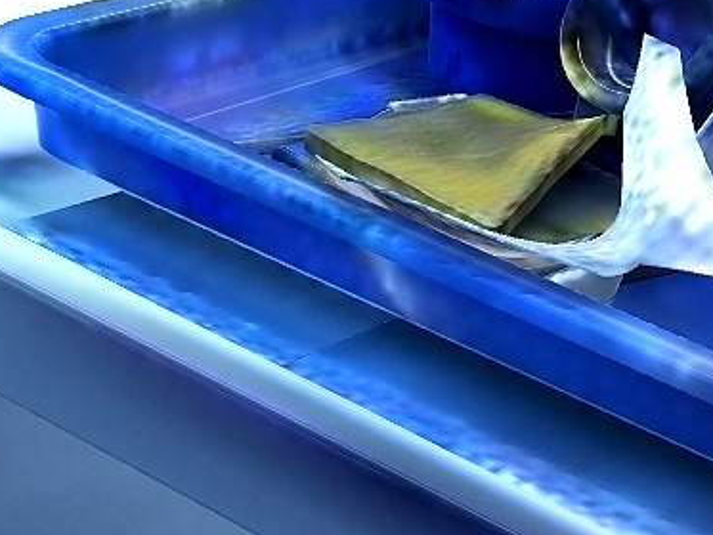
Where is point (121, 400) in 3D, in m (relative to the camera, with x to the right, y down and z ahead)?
(-0.047, 0.027, 0.494)

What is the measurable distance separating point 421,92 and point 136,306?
0.493ft

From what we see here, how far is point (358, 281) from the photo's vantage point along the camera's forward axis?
0.508 m

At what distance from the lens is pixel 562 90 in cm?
62.2

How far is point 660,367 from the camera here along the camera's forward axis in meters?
0.452

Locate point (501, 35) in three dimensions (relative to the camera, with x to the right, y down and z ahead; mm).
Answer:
(37, -58, 613)

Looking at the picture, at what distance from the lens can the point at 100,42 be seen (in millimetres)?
567

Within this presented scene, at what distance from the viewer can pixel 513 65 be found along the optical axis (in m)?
0.617

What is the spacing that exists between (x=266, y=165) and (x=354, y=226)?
28mm

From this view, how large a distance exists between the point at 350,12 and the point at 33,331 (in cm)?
16.7

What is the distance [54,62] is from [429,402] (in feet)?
0.435

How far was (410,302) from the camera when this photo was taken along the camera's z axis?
501 mm

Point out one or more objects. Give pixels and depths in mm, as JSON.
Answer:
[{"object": "crumpled white sheet", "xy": [669, 213], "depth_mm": 470}]

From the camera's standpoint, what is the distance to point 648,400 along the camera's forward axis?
471 mm

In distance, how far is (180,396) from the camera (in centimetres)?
48.3
